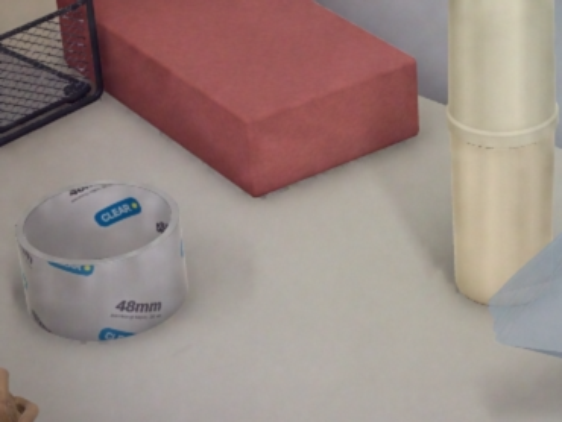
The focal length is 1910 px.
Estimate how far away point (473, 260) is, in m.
0.989
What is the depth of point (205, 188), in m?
1.118
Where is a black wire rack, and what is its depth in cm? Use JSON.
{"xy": [38, 70], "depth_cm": 117.9}
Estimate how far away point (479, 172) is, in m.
0.958
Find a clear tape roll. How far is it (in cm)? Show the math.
Position in the image: (70, 245)
Opposite edges: (21, 269), (183, 251)
Size in the image = sqrt((183 - 21)**2 + (269 - 251)**2) = 163 px
True size ~ 8.4 cm
Distance from the camera = focal length * true size / size in the image = 1910 * 8.4 / 163 = 98.4 cm
